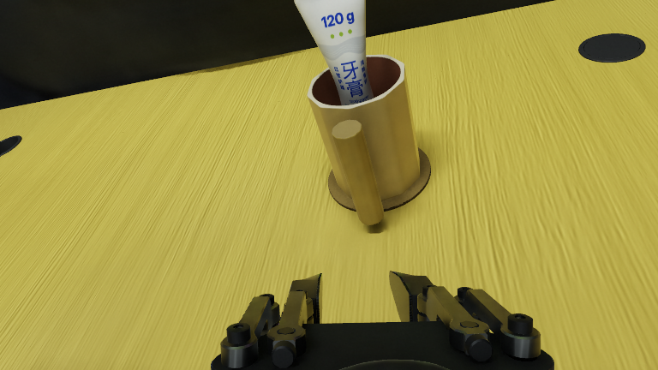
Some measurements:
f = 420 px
Which is closer to the gripper's fingertips, the round brown coaster at (423, 165) or the tan cup at (365, 157)?
the tan cup

How much more forward travel do the fingers need to be level with the surface at (278, 266) in cm?
12.7 cm

Quick one: gripper-relative move to the surface at (62, 312), all three components in cm?
26.3 cm to the left, then 7.8 cm down, then 15.2 cm forward

Up-down offset from the TCP line to the surface at (393, 63), per the wrist camera in cm?
14.4 cm up

How far forward, along the gripper's axis, is the surface at (393, 63) from the tips of the jaws in cm?
12.8 cm

From the jaws, how far left or right is the surface at (278, 266) in cm?
5.8 cm to the left

